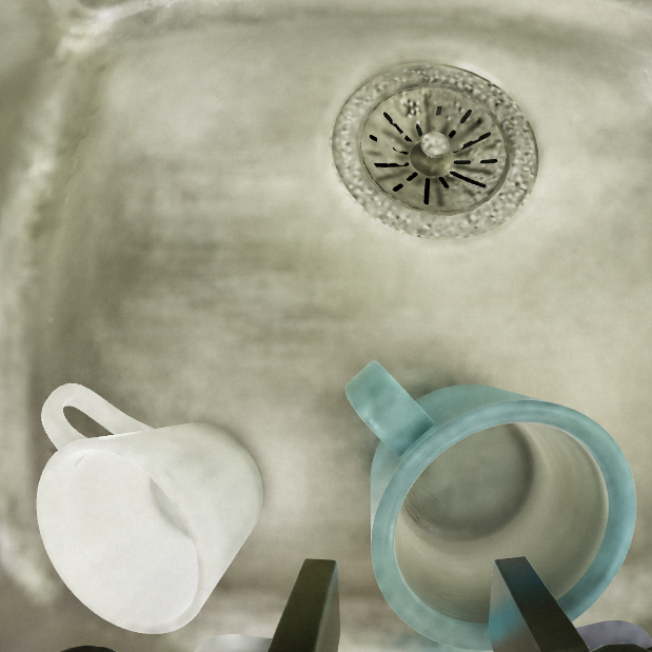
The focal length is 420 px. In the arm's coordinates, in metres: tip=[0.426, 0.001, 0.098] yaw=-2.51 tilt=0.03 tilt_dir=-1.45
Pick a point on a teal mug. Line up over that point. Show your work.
Teal mug: at (565, 485)
Spot straight below the gripper: (397, 483)
Gap right in the picture ≈ 0.064 m
Gap up in the picture ≈ 0.005 m
Picture right, in the arm's axes = (cos(yaw), sin(yaw)) = (cos(-2.51), sin(-2.51)) = (-0.807, -0.590)
Picture up, in the arm's axes = (-sin(yaw), cos(yaw)) = (0.590, -0.807)
Move = gap right × picture right + gap up × picture up = 0.064 × (-0.807, -0.590) + 0.005 × (0.590, -0.807) = (-0.049, -0.042) m
New position = tip + move = (0.426, 0.001) + (-0.049, -0.042) = (0.377, -0.041) m
Distance to move = √((-0.049)² + (-0.042)²) = 0.065 m
Lined up already (within 0.02 m)? 0.065 ≥ 0.02, so no
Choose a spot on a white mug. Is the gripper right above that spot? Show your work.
White mug: at (173, 519)
Spot straight below the gripper: (397, 483)
Gap right in the picture ≈ -0.113 m
Gap up in the picture ≈ -0.030 m
Picture right, in the arm's axes = (cos(yaw), sin(yaw)) = (cos(-2.51), sin(-2.51)) = (-0.807, -0.590)
Picture up, in the arm's axes = (-sin(yaw), cos(yaw)) = (0.590, -0.807)
Move = gap right × picture right + gap up × picture up = -0.113 × (-0.807, -0.590) + (-0.030) × (0.590, -0.807) = (0.073, 0.091) m
New position = tip + move = (0.426, 0.001) + (0.073, 0.091) = (0.499, 0.092) m
Distance to move = √(0.073² + 0.091²) = 0.117 m
Lined up (within 0.02 m)? 0.117 ≥ 0.02, so no
